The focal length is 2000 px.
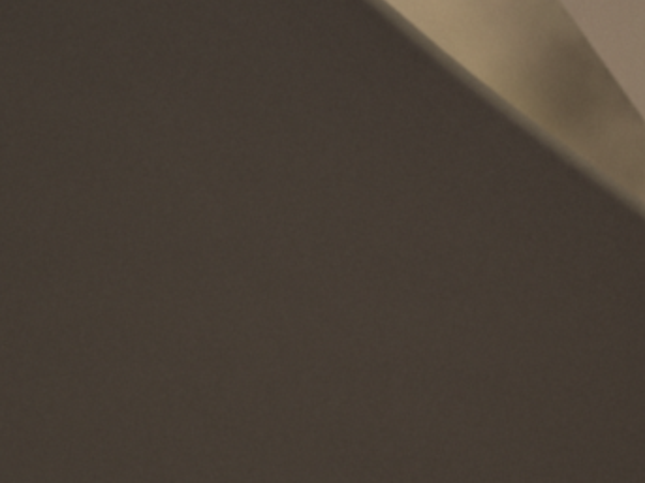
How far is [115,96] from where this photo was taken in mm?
363

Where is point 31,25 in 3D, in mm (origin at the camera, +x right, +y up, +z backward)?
(-54, 40, -376)

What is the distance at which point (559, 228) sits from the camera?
1.137 feet

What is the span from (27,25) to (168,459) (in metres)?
0.10

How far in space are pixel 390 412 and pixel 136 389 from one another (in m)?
0.04

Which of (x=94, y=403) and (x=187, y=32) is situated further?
(x=187, y=32)

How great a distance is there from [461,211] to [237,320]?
45 mm

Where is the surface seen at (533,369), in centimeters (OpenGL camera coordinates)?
(3.4, -2.1, -32.5)

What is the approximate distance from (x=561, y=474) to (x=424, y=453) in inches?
0.86

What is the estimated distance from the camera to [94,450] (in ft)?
1.04

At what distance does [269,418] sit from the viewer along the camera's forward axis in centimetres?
32.0

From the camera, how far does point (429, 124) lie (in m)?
0.36

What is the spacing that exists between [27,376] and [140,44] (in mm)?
75

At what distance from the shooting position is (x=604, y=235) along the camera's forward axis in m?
0.35

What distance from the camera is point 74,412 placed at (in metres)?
0.32

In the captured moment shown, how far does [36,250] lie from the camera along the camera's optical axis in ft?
1.12

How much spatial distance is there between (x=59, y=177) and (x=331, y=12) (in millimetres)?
67

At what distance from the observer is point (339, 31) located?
0.38 meters

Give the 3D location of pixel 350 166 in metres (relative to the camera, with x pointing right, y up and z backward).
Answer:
(0.005, 0.013, -0.352)
